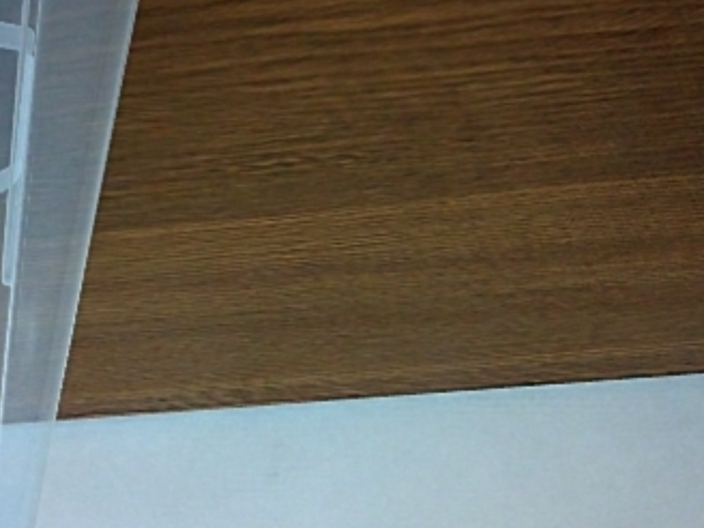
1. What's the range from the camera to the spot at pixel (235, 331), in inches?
16.9in
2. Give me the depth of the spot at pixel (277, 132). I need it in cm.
32.9cm
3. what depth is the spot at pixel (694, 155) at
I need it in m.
0.348m
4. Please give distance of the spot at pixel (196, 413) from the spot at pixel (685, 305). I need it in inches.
8.7in
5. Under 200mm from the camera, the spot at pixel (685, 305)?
No
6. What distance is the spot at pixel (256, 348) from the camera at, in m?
0.443m
